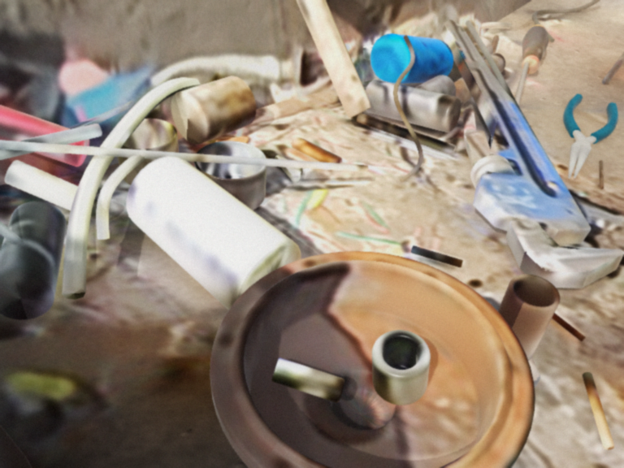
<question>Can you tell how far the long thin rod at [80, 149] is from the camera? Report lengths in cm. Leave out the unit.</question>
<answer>38.7</answer>
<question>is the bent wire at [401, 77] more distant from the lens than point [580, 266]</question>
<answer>yes</answer>
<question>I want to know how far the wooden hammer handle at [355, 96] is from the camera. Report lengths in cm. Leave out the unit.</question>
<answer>53.6</answer>
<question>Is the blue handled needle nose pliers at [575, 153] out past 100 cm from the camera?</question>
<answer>no</answer>
